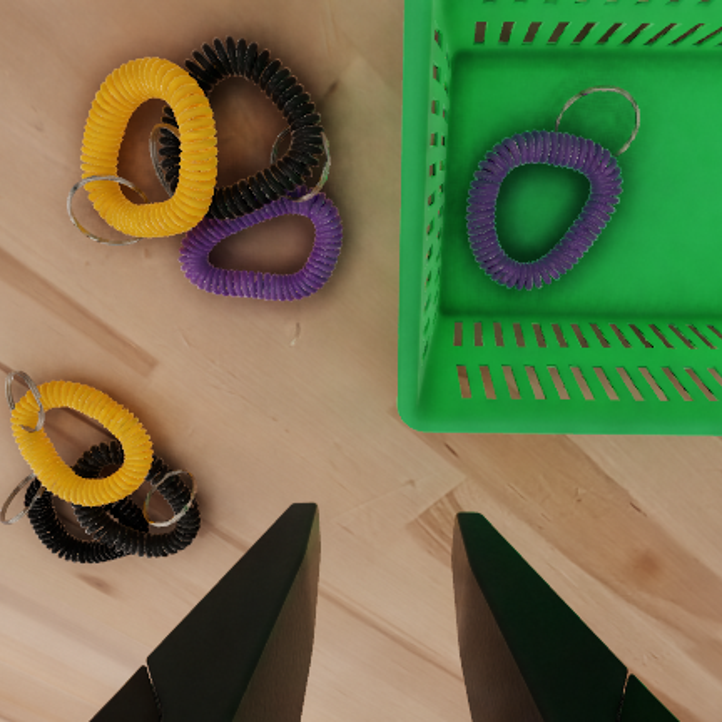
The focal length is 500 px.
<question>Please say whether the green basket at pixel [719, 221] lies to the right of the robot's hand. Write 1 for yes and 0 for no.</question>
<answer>1</answer>
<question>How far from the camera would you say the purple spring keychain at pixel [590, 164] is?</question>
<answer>15 centimetres, roughly.</answer>
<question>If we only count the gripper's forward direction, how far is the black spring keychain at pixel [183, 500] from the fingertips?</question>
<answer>I'd say 11 centimetres.</answer>
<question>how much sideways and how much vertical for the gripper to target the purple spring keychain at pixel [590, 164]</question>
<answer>6 centimetres to the right and 6 centimetres up in the gripper's frame.</answer>
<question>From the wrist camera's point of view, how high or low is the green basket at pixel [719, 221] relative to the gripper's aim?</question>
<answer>The green basket at pixel [719, 221] is 4 centimetres up.</answer>
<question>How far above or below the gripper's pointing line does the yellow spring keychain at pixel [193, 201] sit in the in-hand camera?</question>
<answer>Shift 5 centimetres up to line up.</answer>
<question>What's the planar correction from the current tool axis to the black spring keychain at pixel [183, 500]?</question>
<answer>The alignment correction needed for the black spring keychain at pixel [183, 500] in the tool frame is 9 centimetres to the left and 8 centimetres down.</answer>
